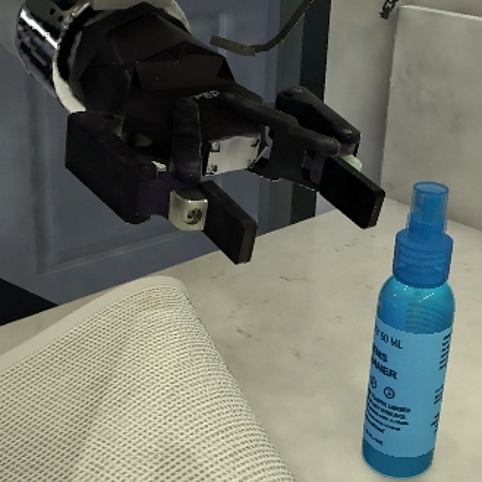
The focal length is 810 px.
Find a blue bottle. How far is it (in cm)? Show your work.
Pixel: (403, 331)
Opposite edges: (369, 373), (443, 383)
Size in pixels = √((443 − 369)² + (383 − 373)²) = 75 px
Physical size ≈ 3.0 cm
Depth = focal length × physical size / size in pixels = 810 × 3.0 / 75 = 32.4 cm
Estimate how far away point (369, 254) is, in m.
0.554
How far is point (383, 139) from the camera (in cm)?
67.2
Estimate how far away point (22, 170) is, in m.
1.818
